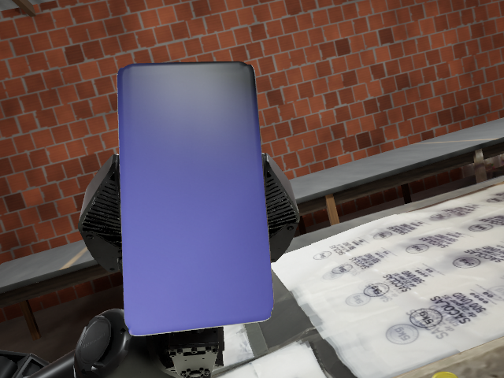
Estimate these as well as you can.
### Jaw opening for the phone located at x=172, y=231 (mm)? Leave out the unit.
77

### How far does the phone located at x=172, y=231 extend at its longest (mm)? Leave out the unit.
148

